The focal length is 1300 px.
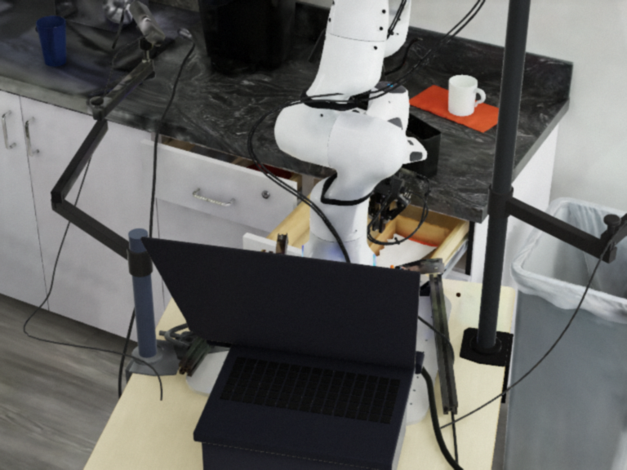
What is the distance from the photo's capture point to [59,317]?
400.6 cm

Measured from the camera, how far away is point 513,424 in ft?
10.810

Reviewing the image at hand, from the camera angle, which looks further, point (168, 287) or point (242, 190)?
point (242, 190)

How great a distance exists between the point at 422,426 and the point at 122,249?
2.056ft

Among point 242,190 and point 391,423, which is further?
point 242,190

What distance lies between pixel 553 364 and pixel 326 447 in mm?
1234

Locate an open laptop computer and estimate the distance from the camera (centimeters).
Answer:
(313,392), 213.5 centimeters

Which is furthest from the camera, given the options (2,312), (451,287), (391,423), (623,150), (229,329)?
(2,312)

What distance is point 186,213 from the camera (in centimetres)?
340.8

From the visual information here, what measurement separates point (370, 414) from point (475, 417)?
0.307 meters

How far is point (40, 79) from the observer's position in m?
3.458

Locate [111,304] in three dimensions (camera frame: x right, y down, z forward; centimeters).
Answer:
(-58.2, 20.1, 374.0)

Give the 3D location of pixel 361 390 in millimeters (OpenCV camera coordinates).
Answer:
(79, 257, 2141)

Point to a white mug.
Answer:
(461, 83)

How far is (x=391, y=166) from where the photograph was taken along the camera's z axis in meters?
2.338

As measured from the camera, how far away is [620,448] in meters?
3.166

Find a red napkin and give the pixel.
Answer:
(482,114)

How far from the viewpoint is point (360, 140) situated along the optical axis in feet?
7.635

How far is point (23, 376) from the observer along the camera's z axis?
148.59 inches

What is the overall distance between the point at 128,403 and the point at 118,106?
3.887ft
